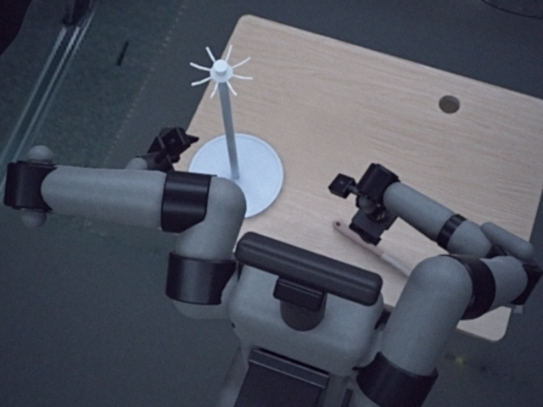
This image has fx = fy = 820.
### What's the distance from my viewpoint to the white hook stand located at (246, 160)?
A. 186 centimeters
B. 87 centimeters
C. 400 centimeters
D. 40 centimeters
A. 186 centimeters

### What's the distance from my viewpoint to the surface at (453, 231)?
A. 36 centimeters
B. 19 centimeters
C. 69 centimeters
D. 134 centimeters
D. 134 centimeters

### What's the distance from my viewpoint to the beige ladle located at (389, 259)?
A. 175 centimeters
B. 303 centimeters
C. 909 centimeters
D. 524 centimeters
A. 175 centimeters

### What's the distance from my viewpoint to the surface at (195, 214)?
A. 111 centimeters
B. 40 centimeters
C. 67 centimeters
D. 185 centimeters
A. 111 centimeters

